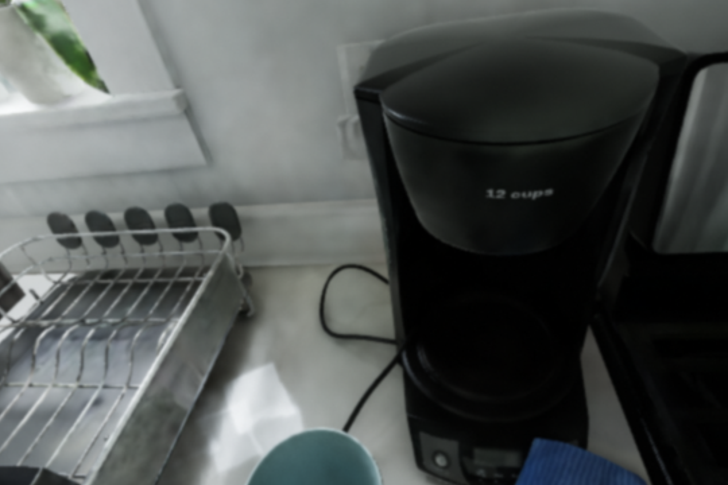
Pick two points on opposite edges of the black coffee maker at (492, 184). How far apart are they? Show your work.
Physical size ≈ 37.4 cm
Endpoints: (418, 470), (537, 11)
Size in the image = √((537 − 418)² + (470 − 11)²) = 474 px
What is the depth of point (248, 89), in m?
0.49
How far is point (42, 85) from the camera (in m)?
0.51
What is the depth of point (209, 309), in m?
0.44
